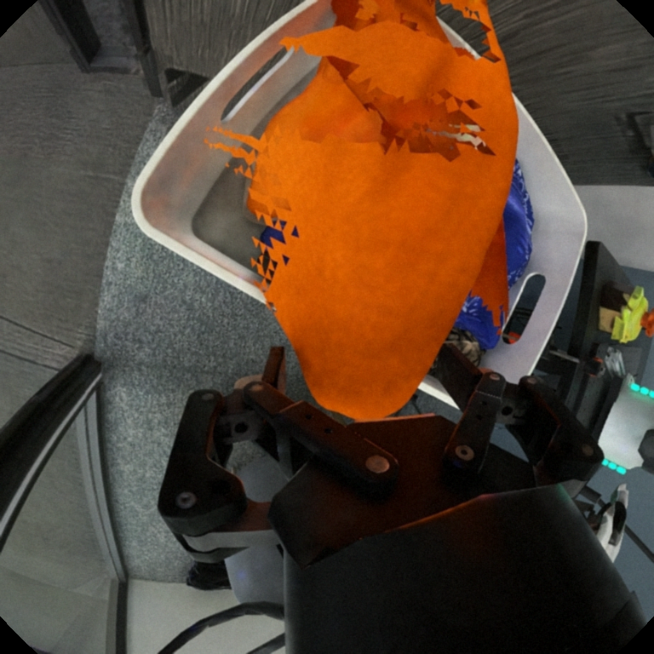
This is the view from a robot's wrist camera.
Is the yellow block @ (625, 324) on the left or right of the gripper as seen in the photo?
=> Right.
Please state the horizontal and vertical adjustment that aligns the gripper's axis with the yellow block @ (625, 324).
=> 41.5 cm right and 2.5 cm down.
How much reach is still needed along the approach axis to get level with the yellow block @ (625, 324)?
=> ~8.1 cm.
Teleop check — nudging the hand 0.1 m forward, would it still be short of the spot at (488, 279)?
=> No.
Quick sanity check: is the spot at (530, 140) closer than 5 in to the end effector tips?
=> No.
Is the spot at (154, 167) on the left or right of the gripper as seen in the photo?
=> Left.
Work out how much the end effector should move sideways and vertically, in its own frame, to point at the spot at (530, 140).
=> 20.4 cm right and 17.6 cm up.
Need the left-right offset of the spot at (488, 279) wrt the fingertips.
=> 11.4 cm right.
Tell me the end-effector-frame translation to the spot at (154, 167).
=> 11.8 cm left, 11.1 cm up and 1.3 cm forward.
